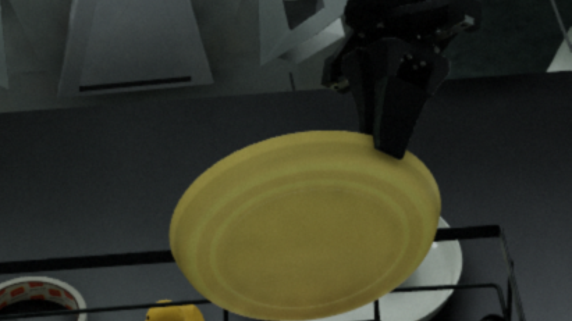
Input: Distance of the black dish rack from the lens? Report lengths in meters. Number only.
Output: 1.83
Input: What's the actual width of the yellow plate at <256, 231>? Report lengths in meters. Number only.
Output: 0.18
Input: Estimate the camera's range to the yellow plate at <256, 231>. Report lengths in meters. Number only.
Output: 1.62
